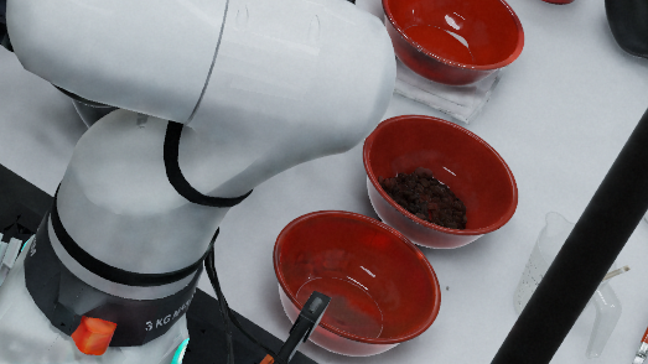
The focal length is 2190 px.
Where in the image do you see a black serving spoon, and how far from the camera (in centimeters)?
[644,20], 252.1 centimeters

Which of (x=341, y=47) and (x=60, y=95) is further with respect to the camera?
(x=60, y=95)

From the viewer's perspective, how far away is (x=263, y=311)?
79.29 inches

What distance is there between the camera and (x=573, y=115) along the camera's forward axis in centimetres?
237.7

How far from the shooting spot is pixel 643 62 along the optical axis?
2491 millimetres

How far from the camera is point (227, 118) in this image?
1.397m

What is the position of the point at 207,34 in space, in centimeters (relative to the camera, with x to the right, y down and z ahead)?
(-7.3, -9.3, 137.0)

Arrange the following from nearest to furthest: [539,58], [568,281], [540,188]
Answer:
1. [568,281]
2. [540,188]
3. [539,58]

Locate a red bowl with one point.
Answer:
(425, 52)

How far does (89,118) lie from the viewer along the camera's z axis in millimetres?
2078

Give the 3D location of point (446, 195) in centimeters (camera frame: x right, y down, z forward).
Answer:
(12.4, 1.3, 219.9)

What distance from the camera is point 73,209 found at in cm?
148.8

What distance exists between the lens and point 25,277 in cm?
154.0

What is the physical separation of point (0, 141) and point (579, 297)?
1016 mm

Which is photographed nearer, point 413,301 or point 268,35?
point 268,35

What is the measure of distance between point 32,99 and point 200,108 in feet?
2.461

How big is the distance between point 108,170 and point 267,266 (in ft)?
1.983

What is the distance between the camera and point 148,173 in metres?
1.459

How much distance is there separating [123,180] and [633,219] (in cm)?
45.7
